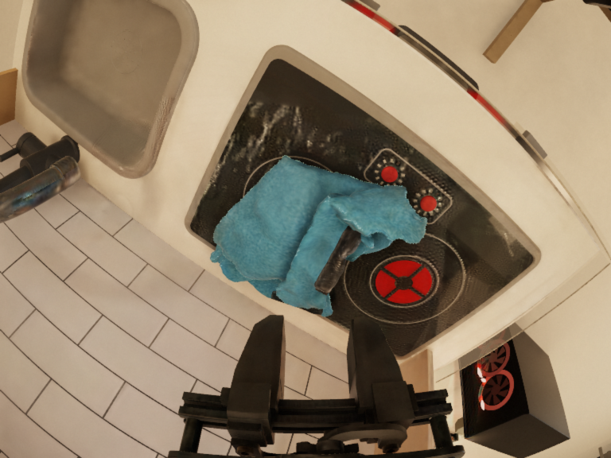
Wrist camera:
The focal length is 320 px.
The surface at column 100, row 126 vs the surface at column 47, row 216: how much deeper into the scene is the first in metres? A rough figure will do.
0.04

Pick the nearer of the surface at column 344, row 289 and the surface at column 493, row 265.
surface at column 493, row 265

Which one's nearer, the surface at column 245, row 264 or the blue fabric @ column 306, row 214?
blue fabric @ column 306, row 214

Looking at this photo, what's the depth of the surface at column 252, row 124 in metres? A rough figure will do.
0.22

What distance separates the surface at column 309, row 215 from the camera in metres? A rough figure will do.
0.22

